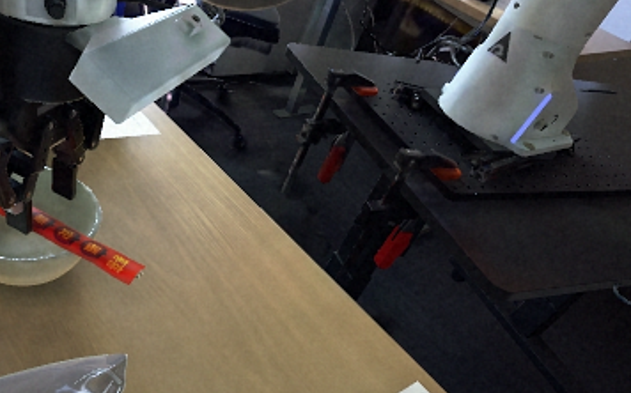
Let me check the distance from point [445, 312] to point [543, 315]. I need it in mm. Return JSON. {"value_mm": 461}
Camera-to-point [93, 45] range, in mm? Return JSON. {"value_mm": 265}
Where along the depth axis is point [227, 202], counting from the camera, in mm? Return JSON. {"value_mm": 623}
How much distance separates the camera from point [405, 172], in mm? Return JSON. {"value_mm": 684}
